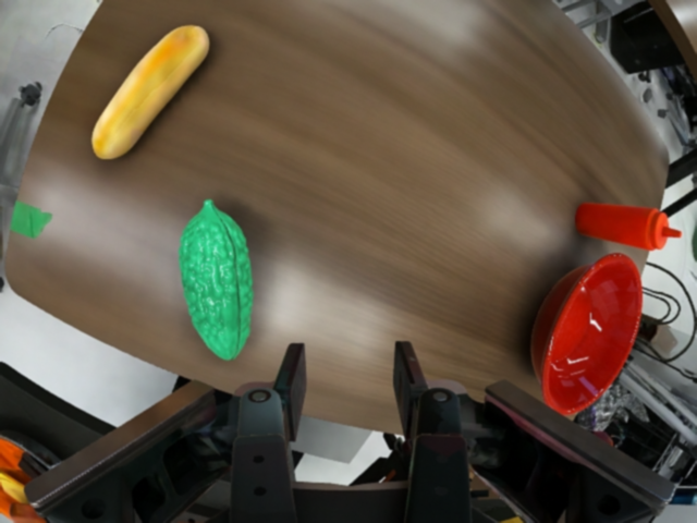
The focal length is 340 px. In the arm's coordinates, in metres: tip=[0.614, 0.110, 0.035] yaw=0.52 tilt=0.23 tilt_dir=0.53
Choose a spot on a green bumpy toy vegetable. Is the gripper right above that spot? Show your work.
Green bumpy toy vegetable: pixel (219, 252)
Spot straight below the gripper: (316, 296)
Offset right in the image ~ -0.056 m
Offset up in the image ~ 0.040 m
Image right, in the arm's axes = (cos(yaw), sin(yaw)) = (cos(0.52), sin(0.52)) = (0.868, 0.497)
Image up, in the arm's axes = (-sin(yaw), cos(yaw)) = (-0.497, 0.868)
Move = offset right * image right + offset up * image up = -0.056 * (0.868, 0.497) + 0.040 * (-0.497, 0.868) = (-0.068, 0.007) m
Goal = tip + move = (0.614, 0.110) + (-0.068, 0.007) = (0.546, 0.117) m
Length of the move = sqrt((-0.068)**2 + 0.007**2) = 0.068 m
Lined up (within 0.02 m)? 0.068 >= 0.02, so no
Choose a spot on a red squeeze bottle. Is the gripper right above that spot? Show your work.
Red squeeze bottle: pixel (645, 232)
Spot straight below the gripper: (316, 296)
Offset right in the image ~ 0.244 m
Offset up in the image ~ 0.052 m
Image right, in the arm's axes = (cos(yaw), sin(yaw)) = (cos(0.52), sin(0.52)) = (0.868, 0.497)
Image up, in the arm's axes = (-sin(yaw), cos(yaw)) = (-0.497, 0.868)
Move = offset right * image right + offset up * image up = 0.244 * (0.868, 0.497) + 0.052 * (-0.497, 0.868) = (0.186, 0.166) m
Goal = tip + move = (0.614, 0.110) + (0.186, 0.166) = (0.800, 0.276) m
Length of the move = sqrt(0.186**2 + 0.166**2) = 0.249 m
Lined up (within 0.02 m)? 0.249 >= 0.02, so no
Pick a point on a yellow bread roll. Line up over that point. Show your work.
Yellow bread roll: pixel (157, 80)
Spot straight below the gripper: (316, 296)
Offset right in the image ~ -0.097 m
Offset up in the image ~ 0.142 m
Image right, in the arm's axes = (cos(yaw), sin(yaw)) = (cos(0.52), sin(0.52)) = (0.868, 0.497)
Image up, in the arm's axes = (-sin(yaw), cos(yaw)) = (-0.497, 0.868)
Move = offset right * image right + offset up * image up = -0.097 * (0.868, 0.497) + 0.142 * (-0.497, 0.868) = (-0.155, 0.075) m
Goal = tip + move = (0.614, 0.110) + (-0.155, 0.075) = (0.459, 0.185) m
Length of the move = sqrt((-0.155)**2 + 0.075**2) = 0.172 m
Lined up before moving (within 0.02 m)? 0.172 >= 0.02, so no
